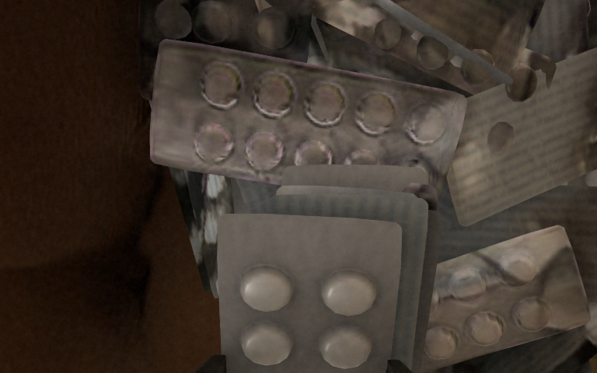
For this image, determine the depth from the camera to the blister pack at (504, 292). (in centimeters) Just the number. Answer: 14.2
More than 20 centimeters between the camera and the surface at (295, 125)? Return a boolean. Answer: False
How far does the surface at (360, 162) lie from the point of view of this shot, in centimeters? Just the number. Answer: 13.1
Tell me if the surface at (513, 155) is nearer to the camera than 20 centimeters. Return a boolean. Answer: True
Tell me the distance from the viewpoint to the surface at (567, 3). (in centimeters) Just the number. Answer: 13.6
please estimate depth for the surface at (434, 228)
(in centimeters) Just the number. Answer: 11.7
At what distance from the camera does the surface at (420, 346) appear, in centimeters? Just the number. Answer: 12.9
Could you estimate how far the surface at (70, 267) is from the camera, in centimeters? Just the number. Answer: 13.9
